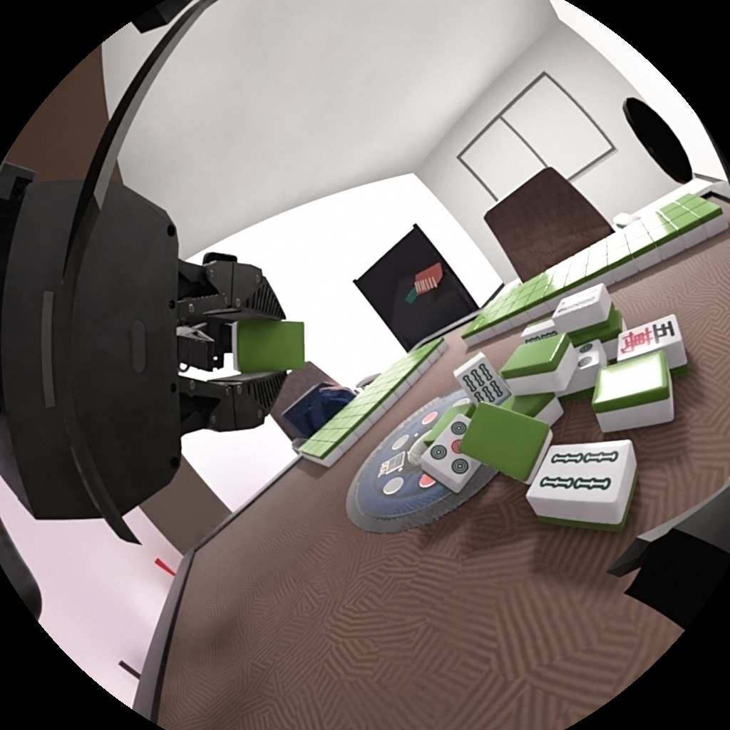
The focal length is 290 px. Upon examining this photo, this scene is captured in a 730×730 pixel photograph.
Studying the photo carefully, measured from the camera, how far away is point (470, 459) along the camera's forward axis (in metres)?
0.183

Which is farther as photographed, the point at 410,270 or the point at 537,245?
the point at 410,270

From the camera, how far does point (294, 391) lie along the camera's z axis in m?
1.704

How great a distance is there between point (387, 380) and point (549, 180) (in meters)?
1.123

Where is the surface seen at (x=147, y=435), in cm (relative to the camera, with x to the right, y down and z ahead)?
(-5.7, 1.8, 5.9)

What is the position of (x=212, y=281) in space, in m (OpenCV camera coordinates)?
(-0.067, -0.037, 0.111)

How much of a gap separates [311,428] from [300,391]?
40.9 cm

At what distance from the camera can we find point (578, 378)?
16.5cm

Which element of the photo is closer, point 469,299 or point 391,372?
point 391,372

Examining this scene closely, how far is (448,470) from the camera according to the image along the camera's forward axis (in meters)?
0.182

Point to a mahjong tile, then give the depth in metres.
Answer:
[524, 442], 0.141 metres

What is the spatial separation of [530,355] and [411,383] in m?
0.372

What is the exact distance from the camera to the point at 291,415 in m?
1.449

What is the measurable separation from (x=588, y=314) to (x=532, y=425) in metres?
0.113

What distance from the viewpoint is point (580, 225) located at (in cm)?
83.8

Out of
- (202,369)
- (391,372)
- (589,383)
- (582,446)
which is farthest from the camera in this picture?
(391,372)

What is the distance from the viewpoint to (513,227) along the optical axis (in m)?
1.033

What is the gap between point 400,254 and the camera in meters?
1.295
